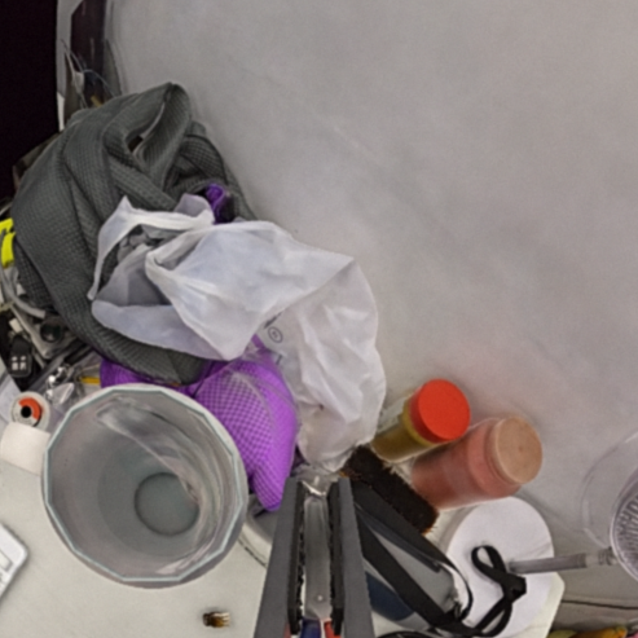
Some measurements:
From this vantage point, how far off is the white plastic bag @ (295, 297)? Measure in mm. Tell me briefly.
Looks like 284 mm.
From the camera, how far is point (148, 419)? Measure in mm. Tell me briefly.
Close to 208 mm.
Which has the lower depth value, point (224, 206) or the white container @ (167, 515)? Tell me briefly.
The white container @ (167, 515) is closer to the camera.
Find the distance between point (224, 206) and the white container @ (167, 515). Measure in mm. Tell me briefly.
approx 352 mm
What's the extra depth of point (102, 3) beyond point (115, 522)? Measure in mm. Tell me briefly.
Around 106 mm, I think.
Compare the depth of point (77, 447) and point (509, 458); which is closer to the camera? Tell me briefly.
I'd say point (77, 447).
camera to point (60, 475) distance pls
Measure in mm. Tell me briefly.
It's roughly 141 mm from the lens.
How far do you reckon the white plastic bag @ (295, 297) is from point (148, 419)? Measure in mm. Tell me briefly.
I'd say 142 mm.
